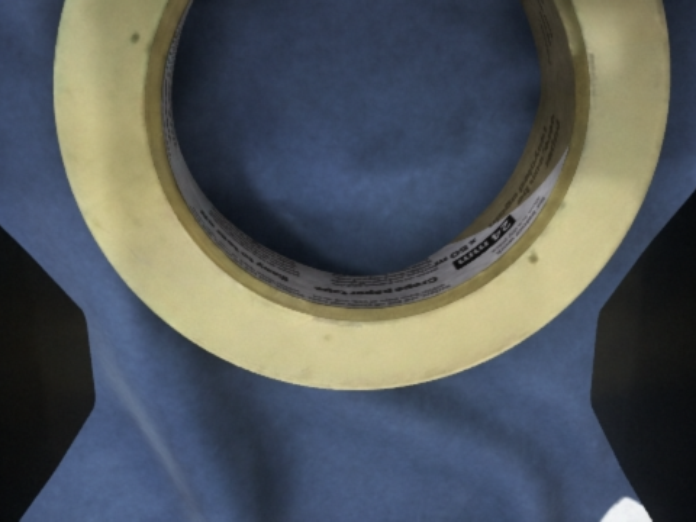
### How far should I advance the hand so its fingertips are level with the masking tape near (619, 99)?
75 millimeters along the approach axis.

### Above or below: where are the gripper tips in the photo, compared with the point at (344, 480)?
The gripper tips appear above the point at (344, 480) in the photo.

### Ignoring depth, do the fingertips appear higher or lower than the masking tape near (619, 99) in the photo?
The fingertips are lower in the photo.

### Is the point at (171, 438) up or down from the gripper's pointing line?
Go down.

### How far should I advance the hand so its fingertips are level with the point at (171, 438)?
72 millimeters along the approach axis.

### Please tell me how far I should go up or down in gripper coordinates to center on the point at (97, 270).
It's 16 millimeters down.

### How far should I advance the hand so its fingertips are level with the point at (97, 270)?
71 millimeters along the approach axis.

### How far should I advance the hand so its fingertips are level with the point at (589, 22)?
73 millimeters along the approach axis.

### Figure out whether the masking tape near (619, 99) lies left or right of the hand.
My answer: right.

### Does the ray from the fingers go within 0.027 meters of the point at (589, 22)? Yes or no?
No

